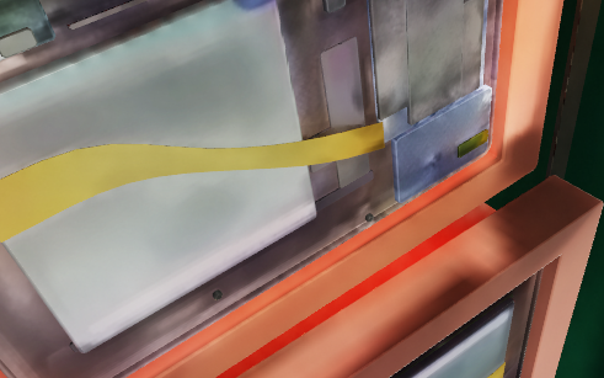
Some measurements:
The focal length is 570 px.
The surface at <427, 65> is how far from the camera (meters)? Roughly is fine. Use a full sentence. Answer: The estimated depth of the surface at <427, 65> from the camera is 0.26 meters.
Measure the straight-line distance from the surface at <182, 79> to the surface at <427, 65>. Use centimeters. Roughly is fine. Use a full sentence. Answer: The surface at <182, 79> and the surface at <427, 65> are 12 centimeters apart.
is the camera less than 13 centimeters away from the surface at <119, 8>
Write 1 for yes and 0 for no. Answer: 0
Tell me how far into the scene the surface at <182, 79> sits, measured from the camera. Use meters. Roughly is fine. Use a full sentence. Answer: Relative to the camera, the surface at <182, 79> sits at a depth of 0.19 meters.
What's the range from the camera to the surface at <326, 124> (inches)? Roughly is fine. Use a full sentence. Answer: The surface at <326, 124> lies at roughly 10 inches from the camera.
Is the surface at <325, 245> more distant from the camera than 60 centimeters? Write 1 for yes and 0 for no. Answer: 0
